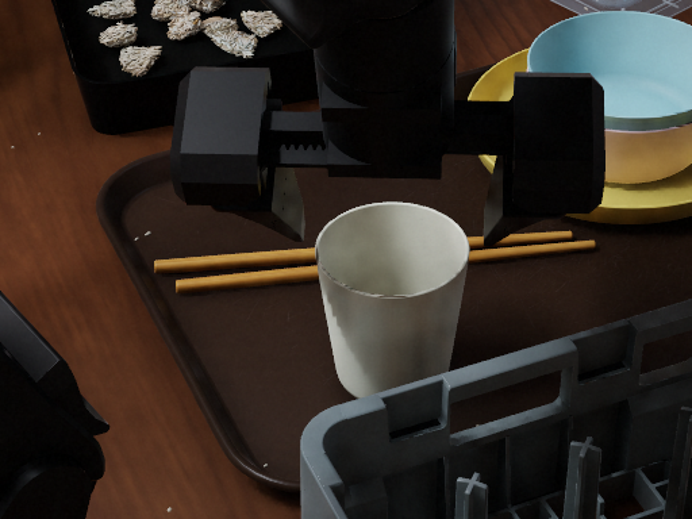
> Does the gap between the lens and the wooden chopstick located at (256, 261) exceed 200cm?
no
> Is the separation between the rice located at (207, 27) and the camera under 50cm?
no
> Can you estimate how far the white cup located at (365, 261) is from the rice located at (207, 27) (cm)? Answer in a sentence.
The 3D distance between the rice located at (207, 27) and the white cup located at (365, 261) comes to 33.1cm.
